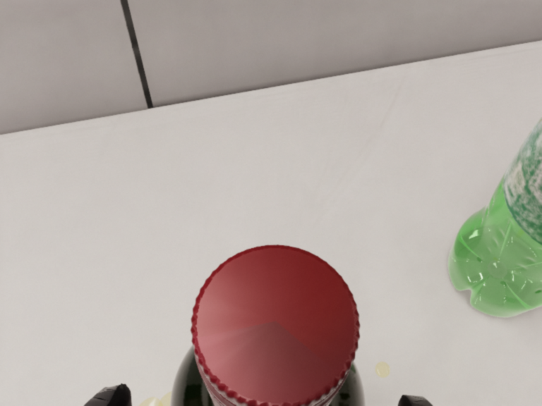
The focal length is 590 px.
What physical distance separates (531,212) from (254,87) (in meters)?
0.225

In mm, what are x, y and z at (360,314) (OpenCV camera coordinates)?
(53, 65, 345)

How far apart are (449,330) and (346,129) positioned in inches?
5.87

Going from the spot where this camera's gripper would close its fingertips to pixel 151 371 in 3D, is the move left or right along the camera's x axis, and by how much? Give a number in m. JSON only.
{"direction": "left", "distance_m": 0.065}

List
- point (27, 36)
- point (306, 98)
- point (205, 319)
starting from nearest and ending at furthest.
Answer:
point (205, 319) → point (27, 36) → point (306, 98)

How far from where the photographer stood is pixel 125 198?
1.240 ft

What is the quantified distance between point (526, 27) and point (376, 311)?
0.241 metres

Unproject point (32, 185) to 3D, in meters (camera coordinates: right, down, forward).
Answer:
(-0.154, -0.012, 0.381)

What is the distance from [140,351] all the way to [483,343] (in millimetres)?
196

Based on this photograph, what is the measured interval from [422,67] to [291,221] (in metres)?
0.159

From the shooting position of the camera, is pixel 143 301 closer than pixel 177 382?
No

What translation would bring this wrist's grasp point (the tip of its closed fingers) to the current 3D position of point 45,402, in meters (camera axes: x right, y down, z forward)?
(-0.121, 0.063, 0.203)

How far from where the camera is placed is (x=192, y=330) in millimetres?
101

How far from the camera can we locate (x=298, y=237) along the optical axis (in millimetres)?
367

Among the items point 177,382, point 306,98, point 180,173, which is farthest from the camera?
point 306,98

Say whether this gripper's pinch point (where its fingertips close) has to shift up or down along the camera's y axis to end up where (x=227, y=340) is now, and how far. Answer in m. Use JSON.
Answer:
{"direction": "up", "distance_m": 0.022}

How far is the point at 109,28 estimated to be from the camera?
33.8 cm

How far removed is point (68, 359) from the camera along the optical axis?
0.331 metres

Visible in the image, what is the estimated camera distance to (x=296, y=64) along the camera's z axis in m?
0.407

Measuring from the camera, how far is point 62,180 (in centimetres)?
38.3

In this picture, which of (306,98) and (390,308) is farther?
(306,98)

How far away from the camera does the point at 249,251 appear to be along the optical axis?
108mm

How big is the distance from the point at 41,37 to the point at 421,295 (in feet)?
0.871

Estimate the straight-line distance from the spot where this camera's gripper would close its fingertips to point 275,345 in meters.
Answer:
0.028

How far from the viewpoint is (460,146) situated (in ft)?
1.311

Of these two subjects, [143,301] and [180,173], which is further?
[180,173]

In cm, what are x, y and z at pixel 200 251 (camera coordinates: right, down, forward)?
(-4.4, 3.0, 36.2)
